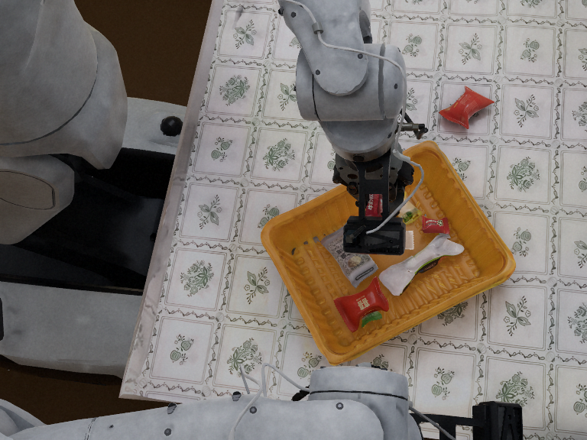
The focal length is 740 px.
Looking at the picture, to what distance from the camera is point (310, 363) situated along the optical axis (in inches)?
38.93

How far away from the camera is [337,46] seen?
27.07 inches

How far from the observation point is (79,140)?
3.283ft

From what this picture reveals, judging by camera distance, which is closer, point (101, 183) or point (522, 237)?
point (522, 237)

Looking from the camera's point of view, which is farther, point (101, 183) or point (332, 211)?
point (101, 183)

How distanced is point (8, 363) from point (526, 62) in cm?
114.1

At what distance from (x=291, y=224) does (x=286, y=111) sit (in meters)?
0.21

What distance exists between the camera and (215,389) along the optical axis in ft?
3.24

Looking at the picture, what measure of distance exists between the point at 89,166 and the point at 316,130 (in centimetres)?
35.2

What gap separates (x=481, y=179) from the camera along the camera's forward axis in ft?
3.44

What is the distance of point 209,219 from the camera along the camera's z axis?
107.6 cm

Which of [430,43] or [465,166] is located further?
[430,43]

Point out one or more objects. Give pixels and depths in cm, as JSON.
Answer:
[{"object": "red snack pack", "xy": [344, 305], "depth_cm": 97.6}, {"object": "red candy", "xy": [435, 227], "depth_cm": 101.1}]

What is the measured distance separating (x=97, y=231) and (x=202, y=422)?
1.10m

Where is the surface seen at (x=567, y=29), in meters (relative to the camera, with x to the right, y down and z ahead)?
(0.410, -0.285, 1.113)

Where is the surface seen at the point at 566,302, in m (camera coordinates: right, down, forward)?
(0.358, 0.108, 0.976)

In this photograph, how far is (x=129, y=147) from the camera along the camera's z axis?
5.135ft

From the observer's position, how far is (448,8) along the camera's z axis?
1.15 metres
